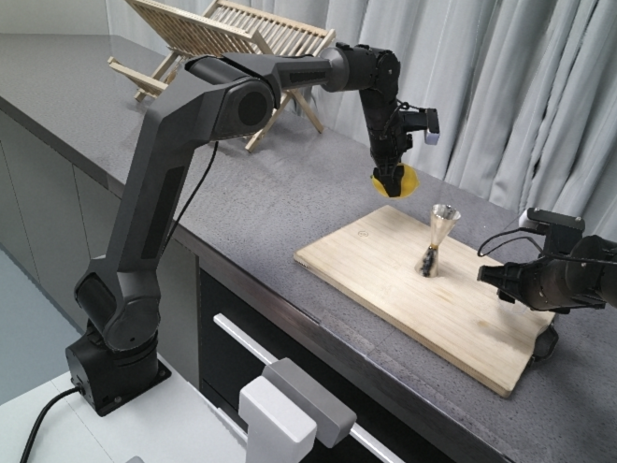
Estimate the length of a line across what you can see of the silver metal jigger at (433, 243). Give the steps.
Physical size ≈ 12.1 cm
Edges: (421, 275), (448, 205)
Apparent size = √((448 − 421)² + (275 − 205)²) = 75 px
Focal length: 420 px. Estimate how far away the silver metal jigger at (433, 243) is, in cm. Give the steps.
Depth = focal length × physical size / apparent size = 420 × 12.1 / 75 = 67.8 cm
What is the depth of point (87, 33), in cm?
169.1
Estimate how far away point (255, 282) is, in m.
0.646
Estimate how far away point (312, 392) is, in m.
0.314
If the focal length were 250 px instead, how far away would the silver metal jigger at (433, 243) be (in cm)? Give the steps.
Depth = focal length × physical size / apparent size = 250 × 12.1 / 75 = 40.3 cm
